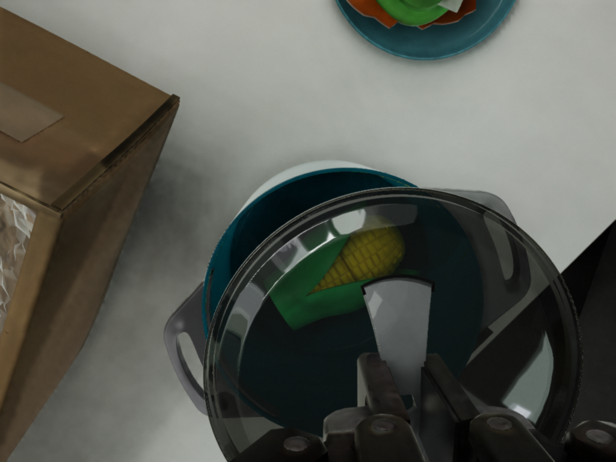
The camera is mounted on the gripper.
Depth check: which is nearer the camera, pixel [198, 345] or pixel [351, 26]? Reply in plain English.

I'd say pixel [198, 345].

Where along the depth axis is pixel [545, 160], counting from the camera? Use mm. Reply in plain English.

That's 315 mm.

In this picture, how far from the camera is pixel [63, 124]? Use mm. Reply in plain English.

Depth: 193 mm.

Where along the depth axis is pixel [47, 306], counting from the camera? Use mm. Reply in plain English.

Depth: 188 mm.

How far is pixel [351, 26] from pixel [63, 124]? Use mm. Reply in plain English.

Best guess: 159 mm.

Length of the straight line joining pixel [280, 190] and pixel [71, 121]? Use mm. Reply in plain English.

Roughly 130 mm.

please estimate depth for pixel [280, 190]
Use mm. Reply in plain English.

Approximately 310 mm.

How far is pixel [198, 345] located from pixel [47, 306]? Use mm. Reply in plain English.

approx 69 mm

